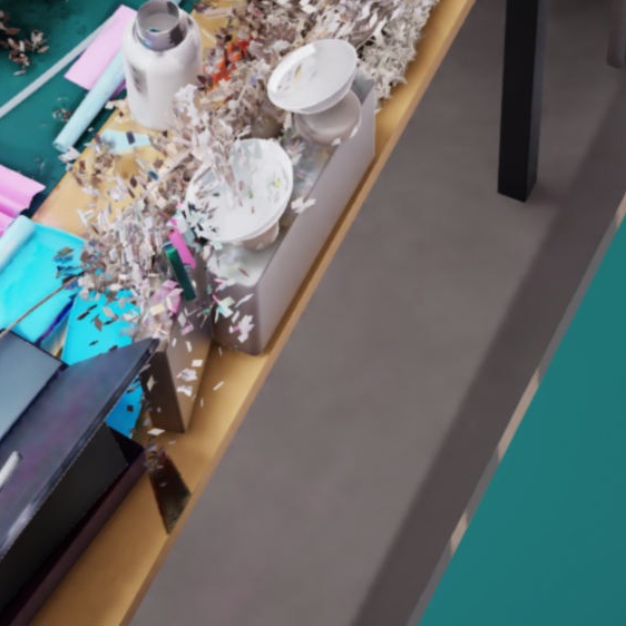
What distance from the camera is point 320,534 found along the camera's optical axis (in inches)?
122.49

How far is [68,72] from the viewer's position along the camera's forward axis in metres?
2.553

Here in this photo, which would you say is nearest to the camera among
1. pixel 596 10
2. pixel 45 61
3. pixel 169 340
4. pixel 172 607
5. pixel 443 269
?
pixel 169 340

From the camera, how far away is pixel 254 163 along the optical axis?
7.442ft

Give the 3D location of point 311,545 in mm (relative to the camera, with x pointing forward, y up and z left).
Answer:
(3104, -274, 2)

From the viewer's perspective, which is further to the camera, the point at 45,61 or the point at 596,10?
the point at 596,10

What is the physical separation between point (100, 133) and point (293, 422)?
76.3 centimetres

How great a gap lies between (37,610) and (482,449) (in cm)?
102.8

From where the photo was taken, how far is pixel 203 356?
7.749 ft

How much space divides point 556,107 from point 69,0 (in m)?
1.003

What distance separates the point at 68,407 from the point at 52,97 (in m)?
0.446

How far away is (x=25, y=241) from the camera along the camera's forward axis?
7.913 feet

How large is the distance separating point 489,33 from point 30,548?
149.2 centimetres

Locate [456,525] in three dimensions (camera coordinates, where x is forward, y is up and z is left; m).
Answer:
(3.112, -0.251, -0.169)

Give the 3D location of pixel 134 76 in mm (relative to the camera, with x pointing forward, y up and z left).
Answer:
(2456, 222, 168)

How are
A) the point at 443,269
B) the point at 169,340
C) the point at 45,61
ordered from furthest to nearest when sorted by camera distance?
the point at 443,269 > the point at 45,61 > the point at 169,340

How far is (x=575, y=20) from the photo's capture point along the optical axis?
11.522 feet

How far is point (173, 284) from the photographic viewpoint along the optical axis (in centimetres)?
225.0

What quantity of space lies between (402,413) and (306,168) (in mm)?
899

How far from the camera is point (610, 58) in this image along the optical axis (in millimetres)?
3456

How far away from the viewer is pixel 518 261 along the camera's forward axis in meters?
3.309

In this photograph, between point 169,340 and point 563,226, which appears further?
point 563,226

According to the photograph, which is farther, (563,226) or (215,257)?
(563,226)
